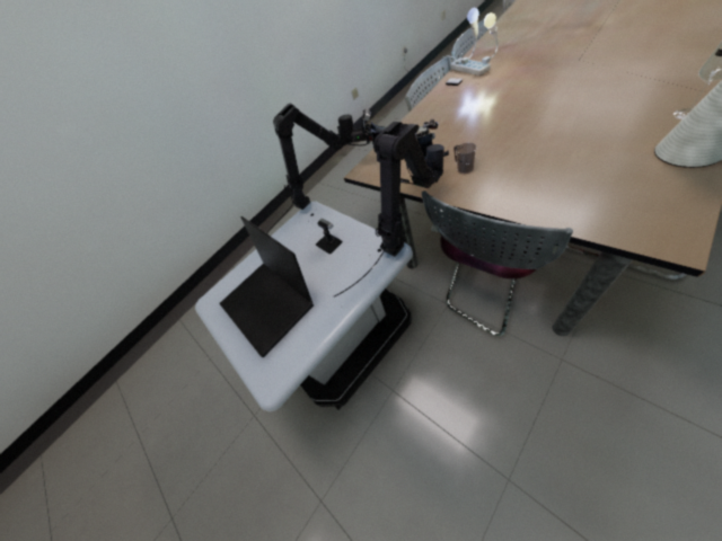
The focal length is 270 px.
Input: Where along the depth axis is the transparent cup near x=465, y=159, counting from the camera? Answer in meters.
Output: 1.099 m
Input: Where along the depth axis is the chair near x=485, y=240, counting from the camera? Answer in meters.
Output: 1.016 m
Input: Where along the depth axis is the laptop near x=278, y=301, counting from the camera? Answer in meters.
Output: 1.077 m
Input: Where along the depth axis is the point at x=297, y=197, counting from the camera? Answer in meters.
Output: 1.322 m
